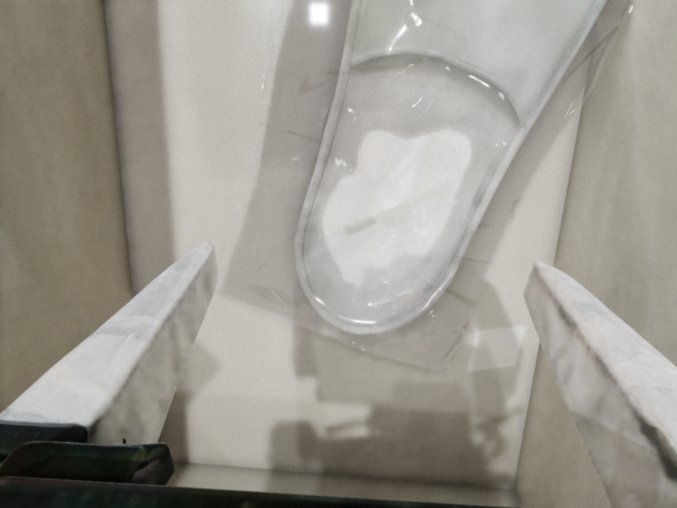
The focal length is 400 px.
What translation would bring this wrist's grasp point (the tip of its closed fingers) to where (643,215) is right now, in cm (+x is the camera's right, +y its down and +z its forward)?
(11.4, -2.2, 3.5)

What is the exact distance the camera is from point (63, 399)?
0.232 feet

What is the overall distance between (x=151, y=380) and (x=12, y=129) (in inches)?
5.64

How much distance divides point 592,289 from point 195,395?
250 millimetres

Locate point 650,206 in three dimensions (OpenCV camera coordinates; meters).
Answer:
(0.125, -0.019, 0.159)

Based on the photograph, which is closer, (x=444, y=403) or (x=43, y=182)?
(x=43, y=182)

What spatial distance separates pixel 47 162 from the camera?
0.182 meters

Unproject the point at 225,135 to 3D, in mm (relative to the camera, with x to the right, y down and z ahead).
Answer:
(-65, -68, 230)

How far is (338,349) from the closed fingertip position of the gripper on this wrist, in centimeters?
14.3

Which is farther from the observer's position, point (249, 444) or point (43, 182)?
point (249, 444)

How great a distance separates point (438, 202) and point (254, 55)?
128mm

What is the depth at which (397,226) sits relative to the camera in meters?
0.212

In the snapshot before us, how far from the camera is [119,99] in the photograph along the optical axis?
22.9cm

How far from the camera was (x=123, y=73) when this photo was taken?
8.85 inches

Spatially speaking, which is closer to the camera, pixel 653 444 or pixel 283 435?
pixel 653 444

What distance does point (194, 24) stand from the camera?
0.709 feet

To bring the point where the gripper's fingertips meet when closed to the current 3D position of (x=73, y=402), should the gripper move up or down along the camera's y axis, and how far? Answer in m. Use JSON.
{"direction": "down", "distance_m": 0.021}

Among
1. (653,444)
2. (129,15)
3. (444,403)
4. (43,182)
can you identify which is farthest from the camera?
(444,403)

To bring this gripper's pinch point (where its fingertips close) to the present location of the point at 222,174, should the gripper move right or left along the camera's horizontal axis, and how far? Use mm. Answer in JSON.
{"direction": "left", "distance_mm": 79}

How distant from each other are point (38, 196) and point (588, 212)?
26.3cm

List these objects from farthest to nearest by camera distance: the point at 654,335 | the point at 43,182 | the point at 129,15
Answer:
the point at 129,15, the point at 43,182, the point at 654,335

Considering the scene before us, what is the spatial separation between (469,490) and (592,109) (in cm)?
25.0

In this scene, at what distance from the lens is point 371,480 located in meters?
0.279

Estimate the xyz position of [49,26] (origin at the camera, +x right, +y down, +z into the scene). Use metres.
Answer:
(-0.131, -0.102, 0.180)

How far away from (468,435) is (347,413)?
0.083m

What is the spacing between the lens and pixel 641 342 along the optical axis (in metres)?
0.091

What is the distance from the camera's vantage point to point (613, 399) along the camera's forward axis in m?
0.083
